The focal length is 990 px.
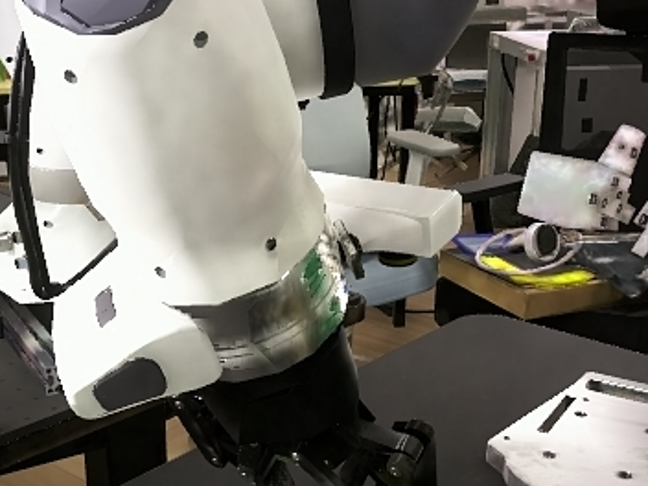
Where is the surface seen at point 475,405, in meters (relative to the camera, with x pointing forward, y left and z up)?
(1.094, -0.166, -0.179)

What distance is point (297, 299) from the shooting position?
1.277ft

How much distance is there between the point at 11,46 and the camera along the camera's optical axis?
97.6 centimetres

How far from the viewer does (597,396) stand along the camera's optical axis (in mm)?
1076

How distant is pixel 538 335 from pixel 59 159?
646 millimetres

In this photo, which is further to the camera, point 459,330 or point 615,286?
point 615,286

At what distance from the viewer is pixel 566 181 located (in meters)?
2.37

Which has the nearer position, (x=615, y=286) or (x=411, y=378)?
(x=411, y=378)

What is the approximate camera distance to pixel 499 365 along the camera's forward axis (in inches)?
47.21

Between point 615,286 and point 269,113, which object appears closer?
point 269,113

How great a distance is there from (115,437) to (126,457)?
3.3 centimetres

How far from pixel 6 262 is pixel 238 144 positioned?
33.53 inches

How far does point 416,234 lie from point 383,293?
1907 millimetres

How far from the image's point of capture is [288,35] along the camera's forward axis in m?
0.40

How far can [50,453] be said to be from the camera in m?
0.99

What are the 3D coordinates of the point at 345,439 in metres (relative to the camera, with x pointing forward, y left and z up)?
(0.463, -0.010, -0.092)

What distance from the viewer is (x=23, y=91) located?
0.40 metres

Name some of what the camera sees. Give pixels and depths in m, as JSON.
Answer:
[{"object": "silver metal plate", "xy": [617, 440], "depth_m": 0.983}]
